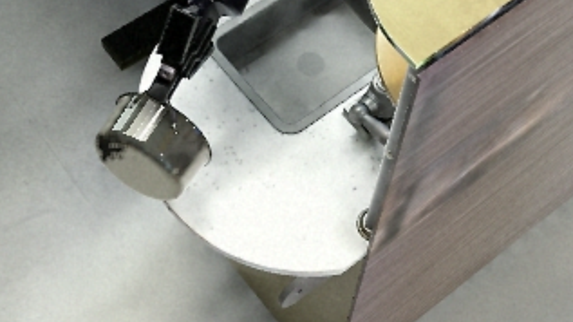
**Question:** For a 0.06 meters opening, is the silver pot located at (176, 152) narrow enough? Return a boolean.
**Answer:** False

